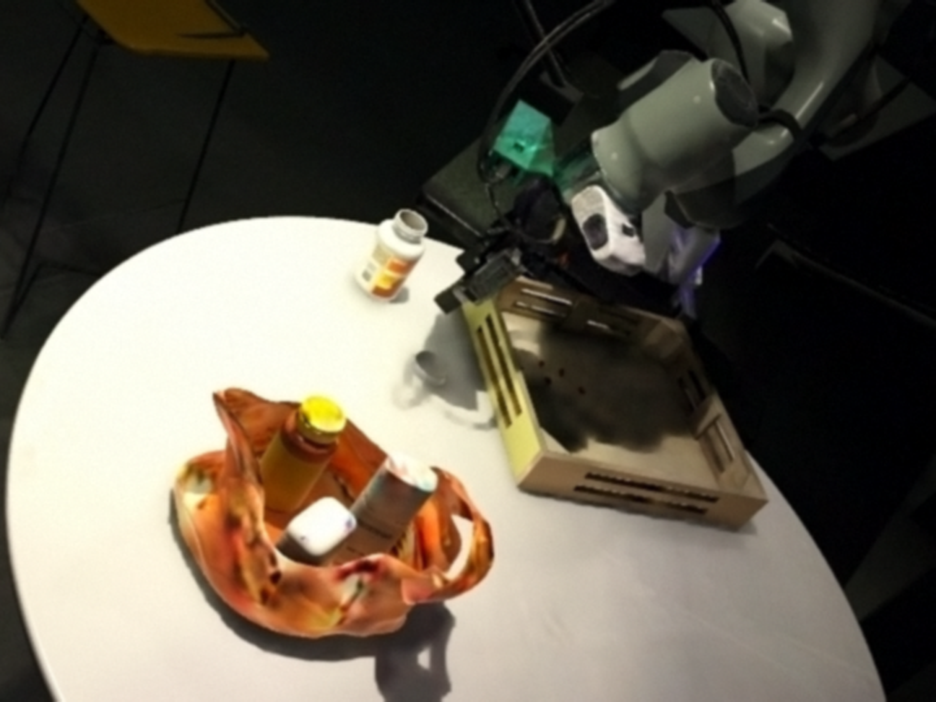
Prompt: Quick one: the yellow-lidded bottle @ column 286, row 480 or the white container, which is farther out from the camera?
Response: white container

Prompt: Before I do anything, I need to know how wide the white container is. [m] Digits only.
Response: 0.05

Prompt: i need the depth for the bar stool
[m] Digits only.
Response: 2.25

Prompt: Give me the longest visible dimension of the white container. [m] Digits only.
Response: 0.10

